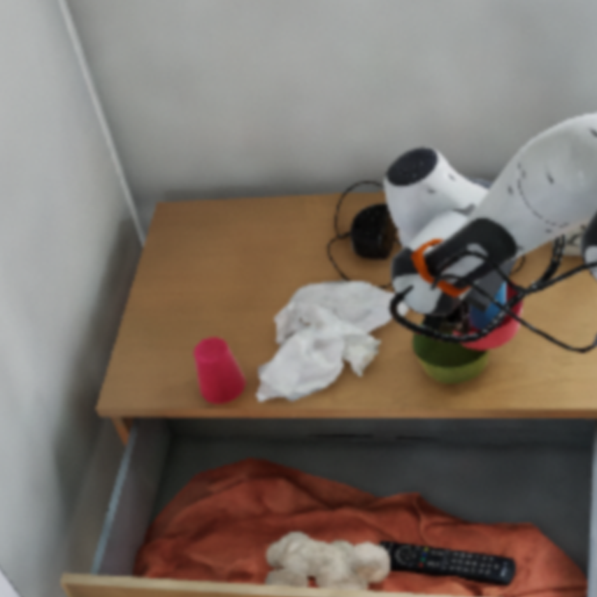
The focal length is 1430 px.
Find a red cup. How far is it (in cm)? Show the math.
Location: (210, 361)
Edges: (200, 341), (230, 401)
Size in pixels = sqrt((230 - 200)**2 + (401 - 341)**2) = 67 px
Physical size ~ 10.7 cm
Depth = focal length * physical size / size in pixels = 1430 * 10.7 / 67 = 228.4 cm
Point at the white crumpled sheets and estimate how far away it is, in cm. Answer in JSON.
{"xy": [337, 303], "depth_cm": 232.4}
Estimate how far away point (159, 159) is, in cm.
259.1
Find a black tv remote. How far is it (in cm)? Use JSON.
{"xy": [412, 554], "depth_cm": 221.7}
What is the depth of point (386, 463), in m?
2.385
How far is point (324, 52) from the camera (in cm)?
232.8
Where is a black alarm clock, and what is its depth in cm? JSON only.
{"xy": [368, 228], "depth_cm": 236.0}
